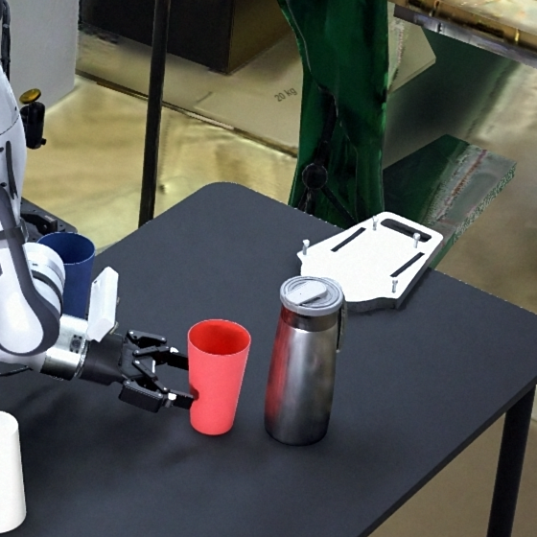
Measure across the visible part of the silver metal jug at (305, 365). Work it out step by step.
Real size ≈ 9.1 cm
Edges: (271, 359), (335, 371)
Size in the image = √((335 − 271)² + (371 − 359)²) = 65 px
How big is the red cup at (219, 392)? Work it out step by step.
Real size ≈ 16.3 cm
Edges: (219, 319), (219, 434)
Size in the image = 434 − 319 = 115 px
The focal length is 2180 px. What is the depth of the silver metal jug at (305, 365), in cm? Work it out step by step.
Depth = focal length × real size ÷ size in the image = 2180 × 9.1 ÷ 65 = 305.2 cm
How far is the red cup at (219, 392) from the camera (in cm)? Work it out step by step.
Depth = focal length × real size ÷ size in the image = 2180 × 16.3 ÷ 115 = 309.0 cm
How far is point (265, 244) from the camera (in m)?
3.50
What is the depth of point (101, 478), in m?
2.99
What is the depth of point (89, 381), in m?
3.05
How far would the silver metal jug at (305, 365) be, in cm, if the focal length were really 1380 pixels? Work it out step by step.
Depth = focal length × real size ÷ size in the image = 1380 × 9.1 ÷ 65 = 193.2 cm
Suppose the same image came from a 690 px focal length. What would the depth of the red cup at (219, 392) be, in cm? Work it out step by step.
Depth = focal length × real size ÷ size in the image = 690 × 16.3 ÷ 115 = 97.8 cm
